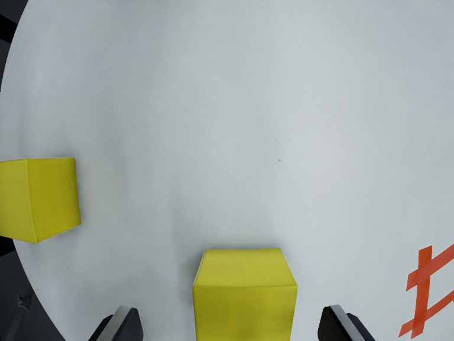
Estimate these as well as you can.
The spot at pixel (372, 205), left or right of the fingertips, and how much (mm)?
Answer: 100 millimeters to the right
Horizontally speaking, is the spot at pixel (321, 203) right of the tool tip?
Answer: yes
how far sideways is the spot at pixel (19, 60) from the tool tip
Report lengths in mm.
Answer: 198 millimeters to the left
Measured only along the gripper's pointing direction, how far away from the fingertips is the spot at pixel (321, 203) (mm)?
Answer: 44 millimeters
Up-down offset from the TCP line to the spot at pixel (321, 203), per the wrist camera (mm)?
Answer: 45 millimeters up
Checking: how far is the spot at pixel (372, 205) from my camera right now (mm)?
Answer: 142 millimeters
